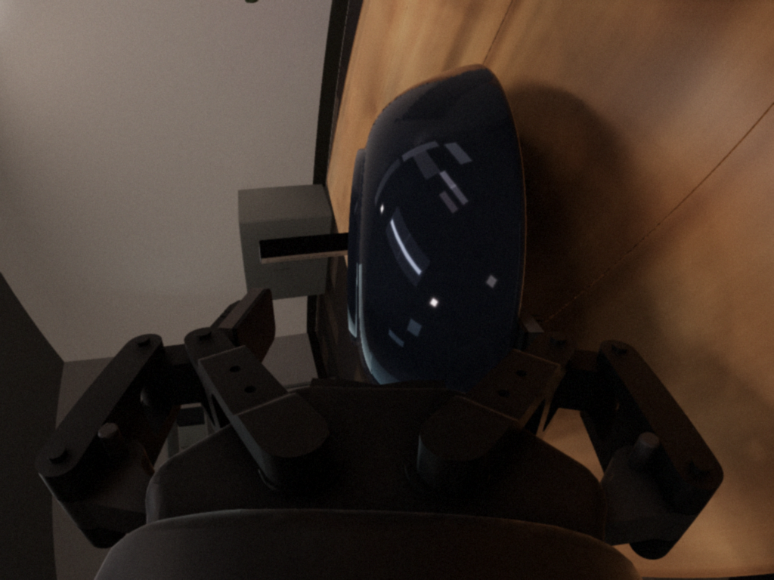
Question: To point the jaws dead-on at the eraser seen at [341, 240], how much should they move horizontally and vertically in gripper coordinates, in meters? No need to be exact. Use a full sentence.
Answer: The in-plane displacement from the gripper axis to the eraser seen at [341, 240] amounts to 0.06 meters left and 0.06 meters down.

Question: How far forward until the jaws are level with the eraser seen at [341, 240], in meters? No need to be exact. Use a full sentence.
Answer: The forward distance from the fingertips along the gripper's pointing direction to the eraser seen at [341, 240] is 0.34 meters.

